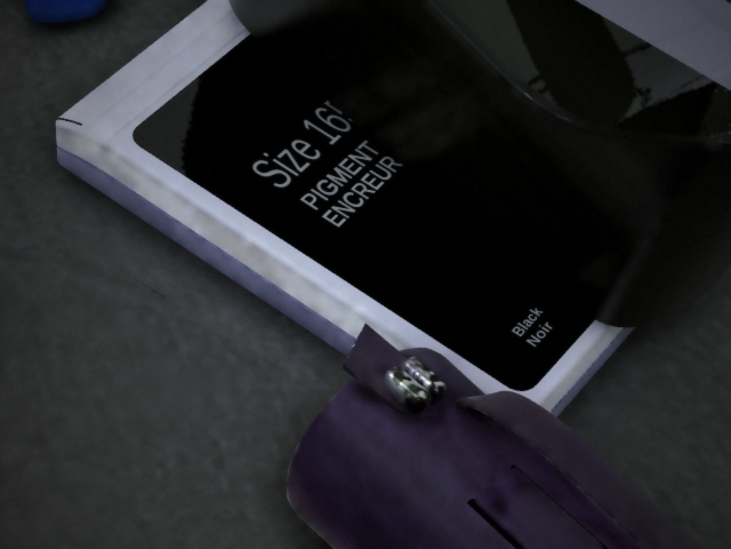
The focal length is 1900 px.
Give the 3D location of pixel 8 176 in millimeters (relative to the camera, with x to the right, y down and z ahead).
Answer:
(-76, -21, 405)

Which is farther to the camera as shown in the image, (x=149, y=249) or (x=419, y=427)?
(x=149, y=249)

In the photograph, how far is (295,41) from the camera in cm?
39.7

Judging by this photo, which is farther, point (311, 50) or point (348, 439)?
point (311, 50)

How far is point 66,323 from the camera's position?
375 mm

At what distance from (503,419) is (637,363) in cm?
8.1

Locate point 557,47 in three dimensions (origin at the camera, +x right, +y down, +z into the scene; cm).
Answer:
(3.6, -4.2, 35.6)

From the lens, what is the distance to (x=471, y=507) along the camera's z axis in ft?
1.052

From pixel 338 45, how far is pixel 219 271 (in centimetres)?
5.3

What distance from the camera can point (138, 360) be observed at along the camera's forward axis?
37.2cm

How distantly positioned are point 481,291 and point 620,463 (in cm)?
4.3

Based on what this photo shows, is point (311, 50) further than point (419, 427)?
Yes

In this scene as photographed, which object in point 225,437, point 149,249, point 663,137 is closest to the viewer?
point 663,137

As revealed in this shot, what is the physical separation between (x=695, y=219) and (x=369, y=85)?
8.2 cm

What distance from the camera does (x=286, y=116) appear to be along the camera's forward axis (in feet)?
1.306

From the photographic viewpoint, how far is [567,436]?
310 mm

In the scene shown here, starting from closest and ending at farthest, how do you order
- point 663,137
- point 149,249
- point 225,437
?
point 663,137 < point 225,437 < point 149,249

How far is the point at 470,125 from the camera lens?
365 mm

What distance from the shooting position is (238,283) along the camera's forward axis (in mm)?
389

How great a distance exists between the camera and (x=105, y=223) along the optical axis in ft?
1.300

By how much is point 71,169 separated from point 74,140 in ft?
0.034

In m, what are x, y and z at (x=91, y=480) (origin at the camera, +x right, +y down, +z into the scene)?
(-0.052, 0.039, 0.358)

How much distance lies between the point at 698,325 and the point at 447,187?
6.1 centimetres
